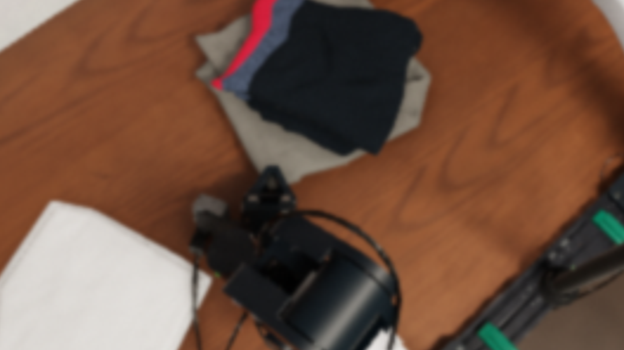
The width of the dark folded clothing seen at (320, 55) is 225 millimetres.
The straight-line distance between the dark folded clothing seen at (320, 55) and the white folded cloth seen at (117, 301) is 413 millimetres.
